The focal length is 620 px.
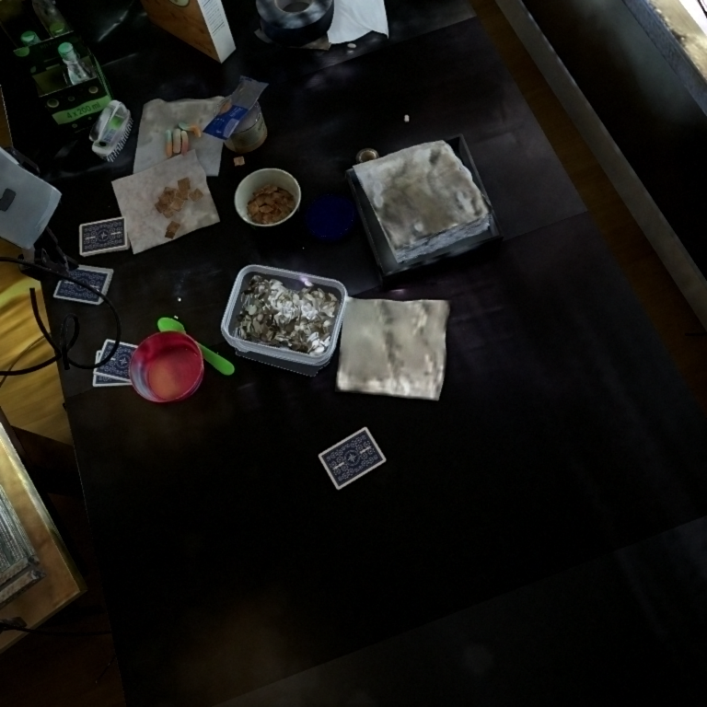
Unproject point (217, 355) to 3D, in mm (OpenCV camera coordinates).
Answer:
(-226, 4, 1034)

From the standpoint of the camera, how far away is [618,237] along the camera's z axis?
1866mm

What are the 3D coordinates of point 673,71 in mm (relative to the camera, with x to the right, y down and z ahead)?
(776, -685, 1507)

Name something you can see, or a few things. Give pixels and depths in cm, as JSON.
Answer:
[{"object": "dark blue round lid", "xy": [327, 210], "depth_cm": 110.5}, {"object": "napkin", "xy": [396, 362], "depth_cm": 101.3}, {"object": "serviette", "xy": [161, 118], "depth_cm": 120.7}, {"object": "single playing card", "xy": [356, 457], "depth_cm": 96.7}]

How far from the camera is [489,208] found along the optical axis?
0.988m

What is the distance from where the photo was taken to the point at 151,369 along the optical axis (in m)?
1.039

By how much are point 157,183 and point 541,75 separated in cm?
148.8

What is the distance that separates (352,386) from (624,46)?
50.92 inches

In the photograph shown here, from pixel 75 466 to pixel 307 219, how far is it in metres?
0.701

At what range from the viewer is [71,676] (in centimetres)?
158.4

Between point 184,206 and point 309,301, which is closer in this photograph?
point 309,301

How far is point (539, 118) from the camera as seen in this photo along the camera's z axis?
202.3 centimetres

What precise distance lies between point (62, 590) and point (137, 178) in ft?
2.372

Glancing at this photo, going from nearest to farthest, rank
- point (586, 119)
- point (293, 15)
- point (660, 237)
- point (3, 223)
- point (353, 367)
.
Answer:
point (3, 223), point (353, 367), point (293, 15), point (660, 237), point (586, 119)

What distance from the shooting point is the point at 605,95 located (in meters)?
1.805

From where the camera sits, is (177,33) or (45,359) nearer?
(177,33)

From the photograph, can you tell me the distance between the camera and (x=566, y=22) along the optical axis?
1.851 metres

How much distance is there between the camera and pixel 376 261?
3.377 ft
